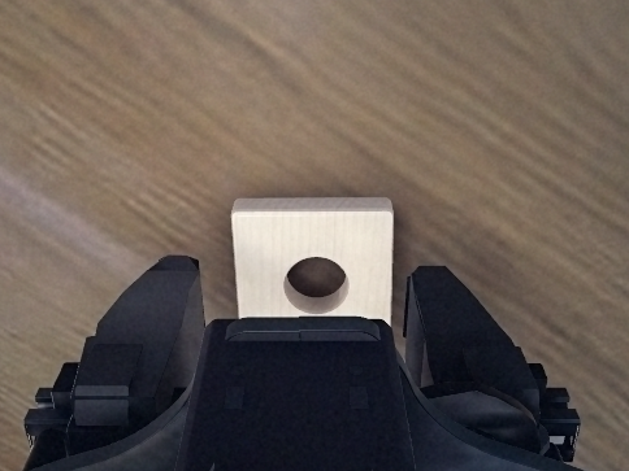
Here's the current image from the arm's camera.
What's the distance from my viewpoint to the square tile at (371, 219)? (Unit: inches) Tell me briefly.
Somewhere near 7.8 inches.
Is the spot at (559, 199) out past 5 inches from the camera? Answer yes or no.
yes
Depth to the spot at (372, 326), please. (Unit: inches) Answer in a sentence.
That's 4.2 inches.
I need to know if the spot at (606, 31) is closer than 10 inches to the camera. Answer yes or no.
yes
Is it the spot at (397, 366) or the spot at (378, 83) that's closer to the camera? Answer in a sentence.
The spot at (397, 366) is closer to the camera.
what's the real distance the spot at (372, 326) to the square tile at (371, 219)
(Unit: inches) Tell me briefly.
roughly 3.6 inches
